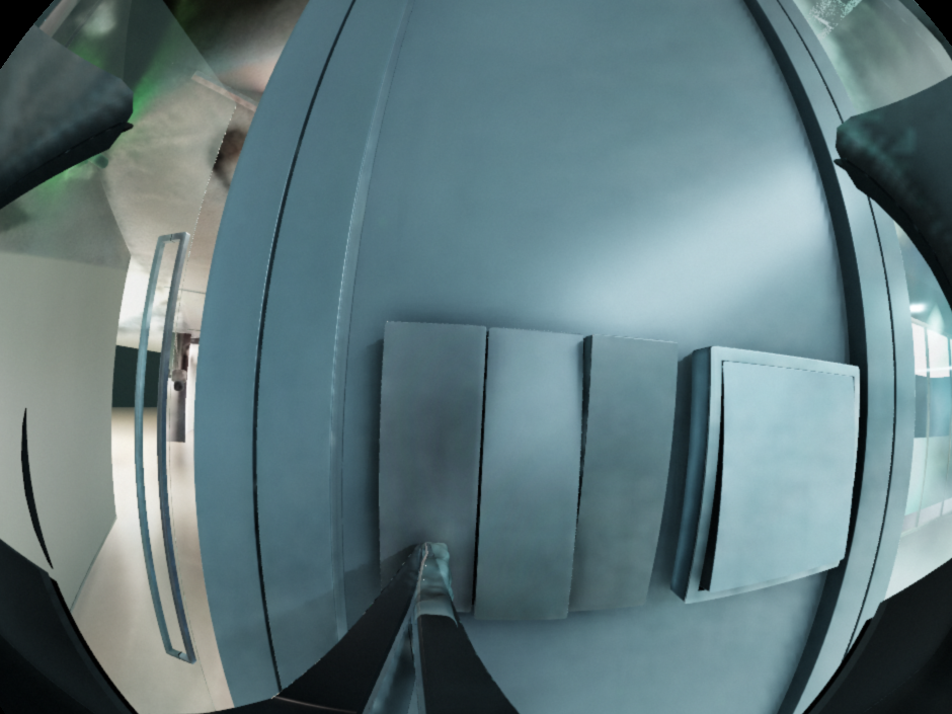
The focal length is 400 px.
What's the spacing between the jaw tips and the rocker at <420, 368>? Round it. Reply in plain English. Distance from the fingertips to the rocker at <420, 368>: 5 centimeters.
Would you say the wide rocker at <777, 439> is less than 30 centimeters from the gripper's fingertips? Yes
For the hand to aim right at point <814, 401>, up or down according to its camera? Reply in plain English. To line up on point <814, 401>, the camera view shows the gripper should go up.
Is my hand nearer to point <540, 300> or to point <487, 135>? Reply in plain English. Relative to the fingertips, the closer of point <540, 300> and point <487, 135> is point <540, 300>.
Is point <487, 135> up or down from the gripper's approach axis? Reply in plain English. In gripper coordinates, pointing straight at point <487, 135> requires the gripper to move up.
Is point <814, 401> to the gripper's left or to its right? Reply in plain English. Point <814, 401> lies to the gripper's right.
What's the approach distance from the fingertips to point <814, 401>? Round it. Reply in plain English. Moving straight along its axis, the tool tip reaches the level of point <814, 401> after 2 centimeters.
